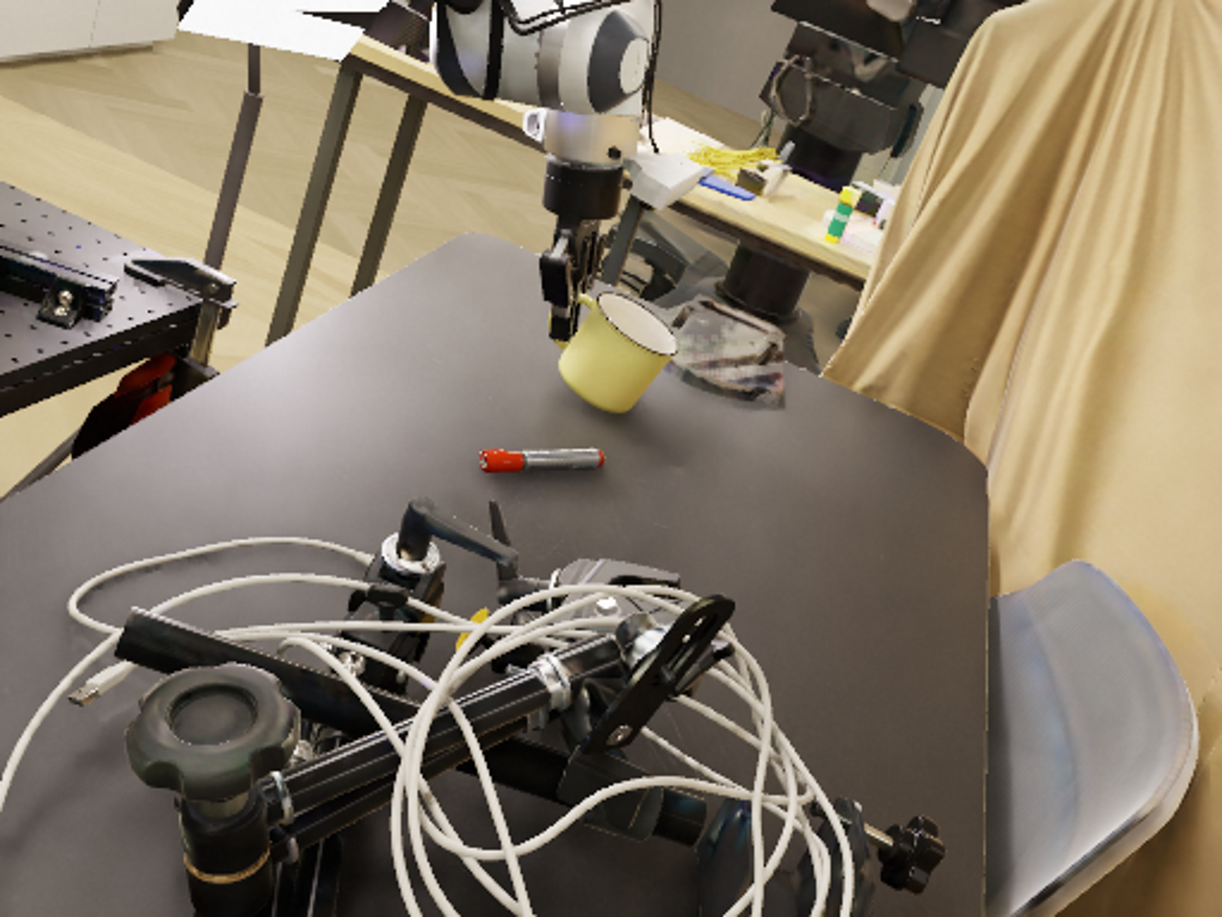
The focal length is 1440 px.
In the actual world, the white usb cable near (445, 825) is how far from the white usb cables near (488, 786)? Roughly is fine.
3 cm

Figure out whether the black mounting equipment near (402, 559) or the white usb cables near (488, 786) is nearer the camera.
The white usb cables

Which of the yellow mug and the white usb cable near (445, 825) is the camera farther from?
The yellow mug

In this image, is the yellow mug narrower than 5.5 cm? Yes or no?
No

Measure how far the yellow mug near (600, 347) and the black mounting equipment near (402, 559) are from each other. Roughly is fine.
56 cm

